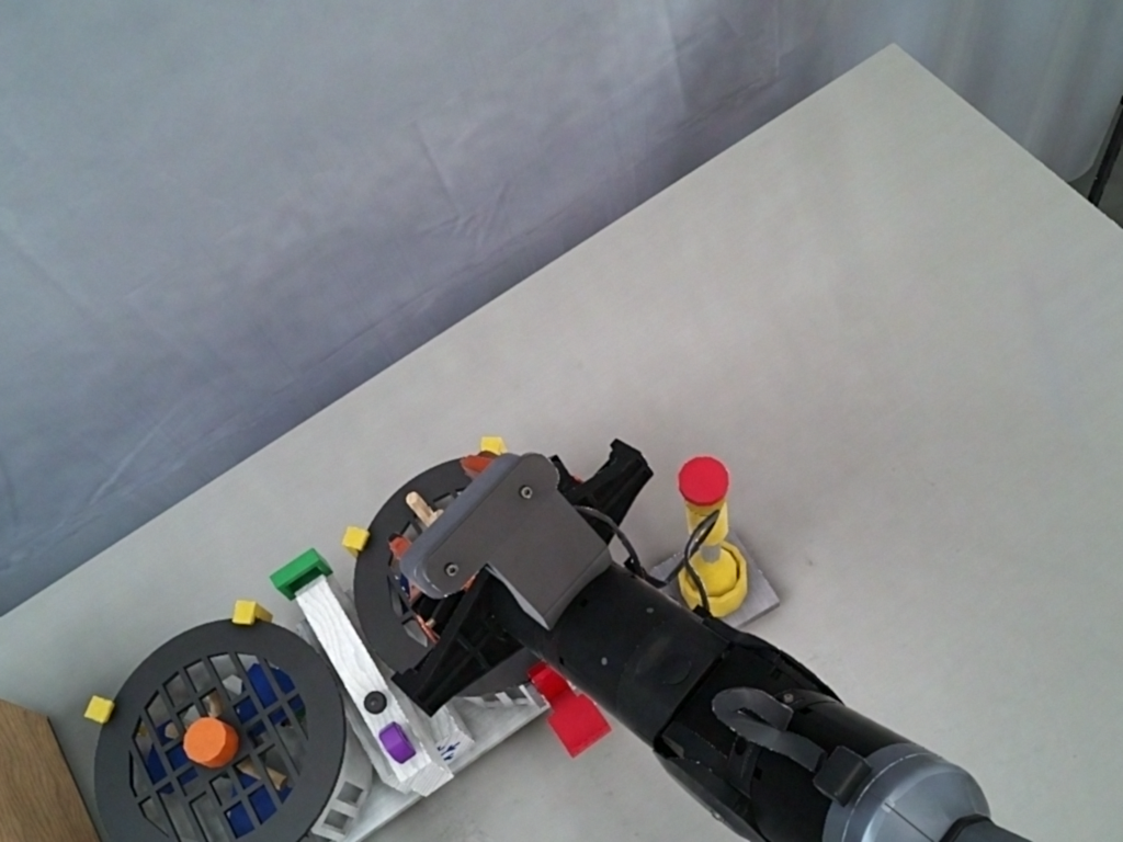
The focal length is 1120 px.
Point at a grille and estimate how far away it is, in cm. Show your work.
Location: (211, 762)
Endpoints: (100, 730), (346, 730)
Span in the image = 346 - 100 = 246 px
Physical span: about 14.8 cm
Depth = focal length * physical span / span in the image = 1120 * 14.8 / 246 = 67.4 cm
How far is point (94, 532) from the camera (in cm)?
92.3
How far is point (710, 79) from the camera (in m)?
0.949
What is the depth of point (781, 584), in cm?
74.0
